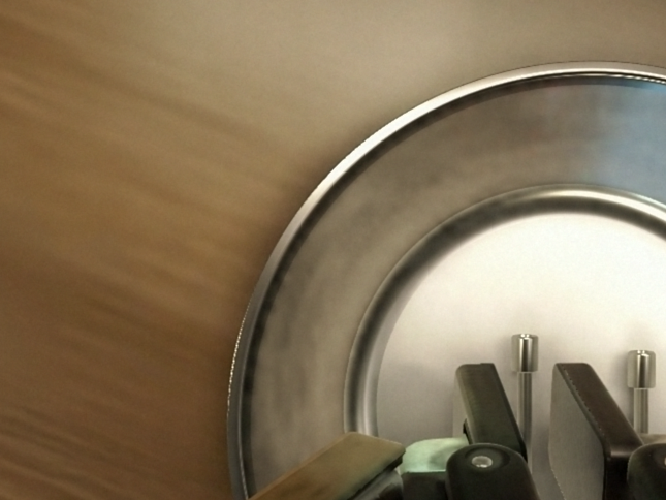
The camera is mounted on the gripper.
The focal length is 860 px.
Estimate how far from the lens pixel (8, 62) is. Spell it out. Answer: Nineteen centimetres
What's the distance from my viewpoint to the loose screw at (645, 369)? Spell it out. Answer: Seventeen centimetres
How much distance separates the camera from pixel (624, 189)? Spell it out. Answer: Eighteen centimetres
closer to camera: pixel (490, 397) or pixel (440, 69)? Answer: Pixel (490, 397)
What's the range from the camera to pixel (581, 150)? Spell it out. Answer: Seventeen centimetres
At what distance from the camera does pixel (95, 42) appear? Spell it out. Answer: Nineteen centimetres
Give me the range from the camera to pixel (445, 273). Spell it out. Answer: Eighteen centimetres
